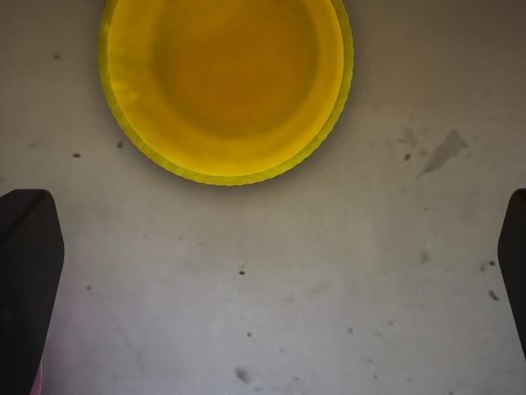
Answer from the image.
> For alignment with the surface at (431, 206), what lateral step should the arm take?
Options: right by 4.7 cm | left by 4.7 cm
right by 4.7 cm
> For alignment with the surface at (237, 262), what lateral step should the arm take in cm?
left by 1.0 cm
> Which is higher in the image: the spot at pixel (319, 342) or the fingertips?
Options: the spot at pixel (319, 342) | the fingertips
the fingertips
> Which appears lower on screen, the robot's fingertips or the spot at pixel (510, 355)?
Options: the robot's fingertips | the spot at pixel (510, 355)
the spot at pixel (510, 355)
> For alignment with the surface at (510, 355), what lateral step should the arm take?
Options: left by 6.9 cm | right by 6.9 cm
right by 6.9 cm
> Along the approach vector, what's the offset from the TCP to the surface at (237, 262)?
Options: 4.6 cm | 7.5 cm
7.5 cm
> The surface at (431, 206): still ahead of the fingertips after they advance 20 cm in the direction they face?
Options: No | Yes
No
